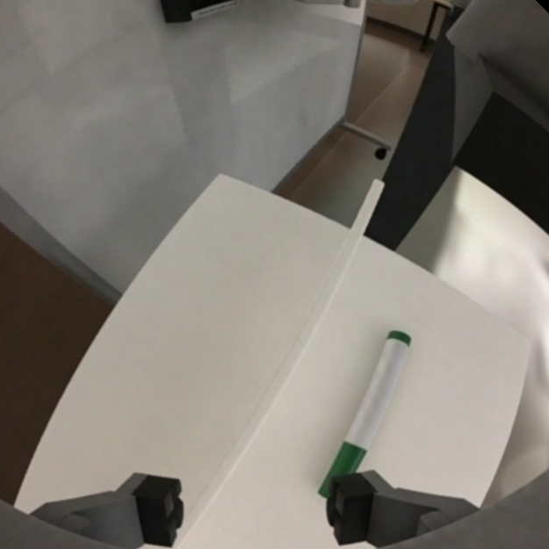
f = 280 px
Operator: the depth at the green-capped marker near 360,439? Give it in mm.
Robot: That's 157mm.
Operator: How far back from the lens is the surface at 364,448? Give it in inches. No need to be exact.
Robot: Around 6in.
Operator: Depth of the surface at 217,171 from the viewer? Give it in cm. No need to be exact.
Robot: Looks like 58cm.
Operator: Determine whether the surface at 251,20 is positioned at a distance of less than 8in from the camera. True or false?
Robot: false
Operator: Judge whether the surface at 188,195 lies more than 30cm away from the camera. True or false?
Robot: true
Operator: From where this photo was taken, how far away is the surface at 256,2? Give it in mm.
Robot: The camera is 338mm from the surface at 256,2.
